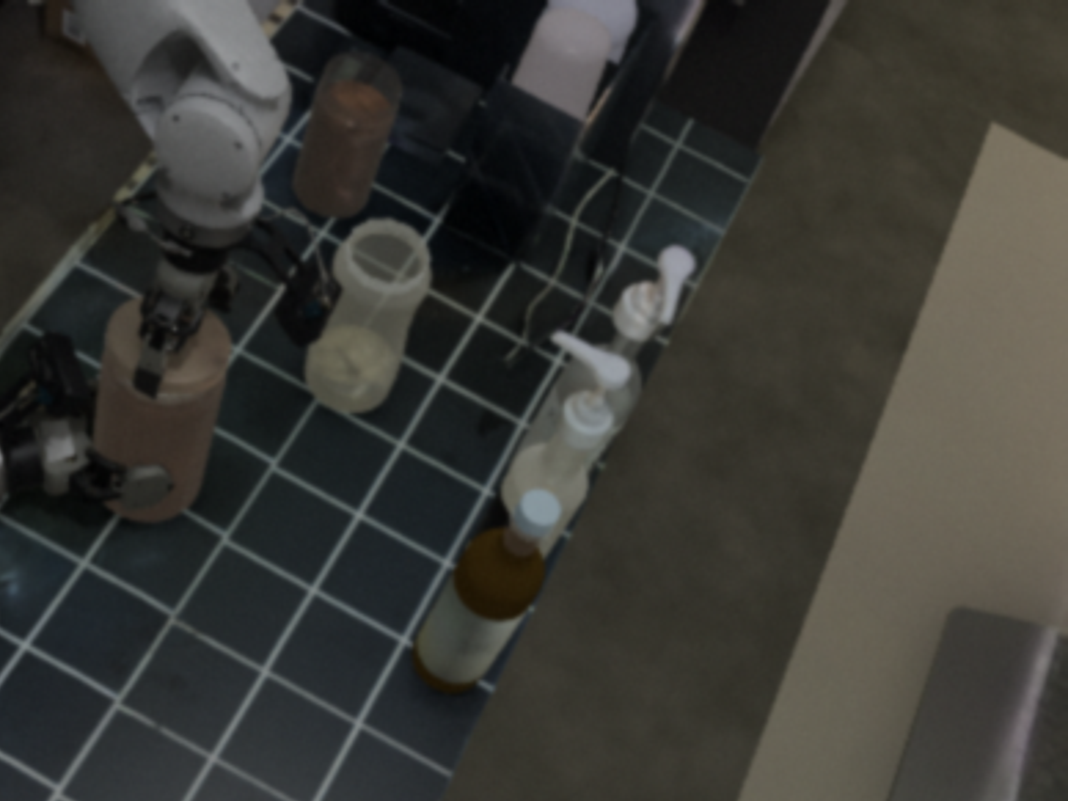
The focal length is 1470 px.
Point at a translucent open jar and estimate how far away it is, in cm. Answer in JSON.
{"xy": [367, 370], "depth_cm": 144.6}
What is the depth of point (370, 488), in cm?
147.8
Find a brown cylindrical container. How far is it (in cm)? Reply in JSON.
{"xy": [334, 119], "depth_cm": 151.6}
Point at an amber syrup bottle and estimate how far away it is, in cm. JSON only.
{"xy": [502, 571], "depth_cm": 120.6}
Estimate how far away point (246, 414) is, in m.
1.491
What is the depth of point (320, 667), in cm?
137.0
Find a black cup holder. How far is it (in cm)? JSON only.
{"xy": [521, 150], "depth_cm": 153.3}
